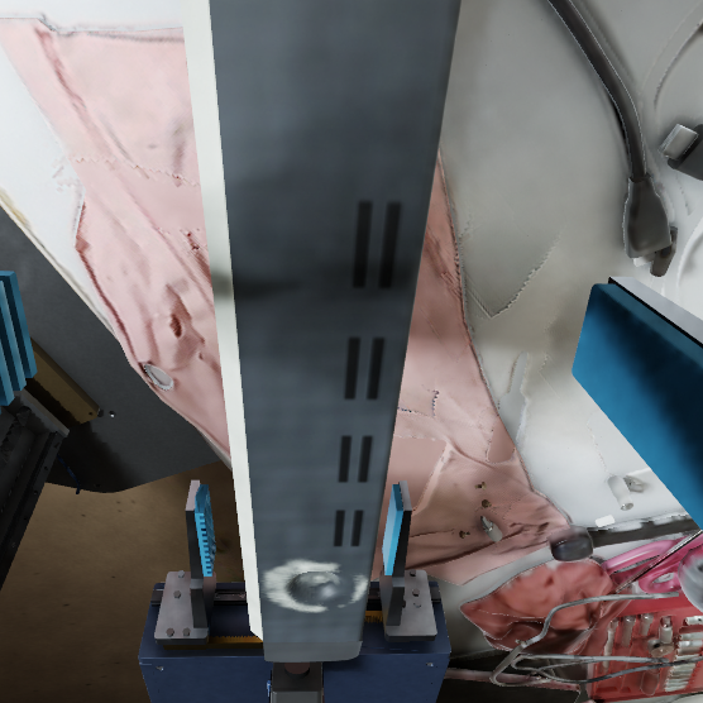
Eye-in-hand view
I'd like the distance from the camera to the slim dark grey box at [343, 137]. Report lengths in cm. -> About 8.2 centimeters.
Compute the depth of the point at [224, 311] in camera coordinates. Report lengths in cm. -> About 10.2 centimeters.
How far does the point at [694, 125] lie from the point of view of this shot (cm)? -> About 28.9 centimeters.
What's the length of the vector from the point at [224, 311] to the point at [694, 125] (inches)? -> About 11.1 inches.
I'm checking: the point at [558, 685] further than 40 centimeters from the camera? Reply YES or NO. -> YES.
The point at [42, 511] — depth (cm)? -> About 172.4 centimeters.
